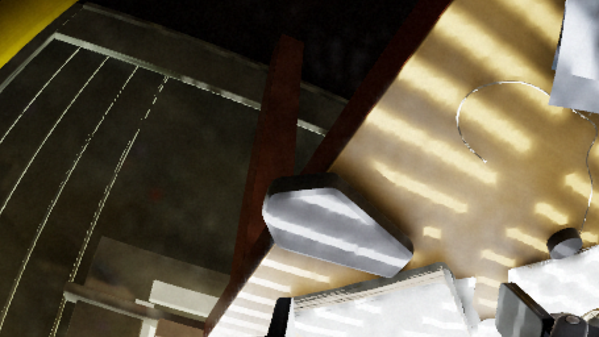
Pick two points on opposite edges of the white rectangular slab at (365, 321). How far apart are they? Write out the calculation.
Real size ≈ 17.0 cm
Edge pixels: (302, 336), (472, 298)
Size in the image = √((472 − 302)² + (336 − 298)²) = 174 px
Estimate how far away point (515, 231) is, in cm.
28.2
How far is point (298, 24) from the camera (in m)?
0.89
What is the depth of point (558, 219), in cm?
27.2
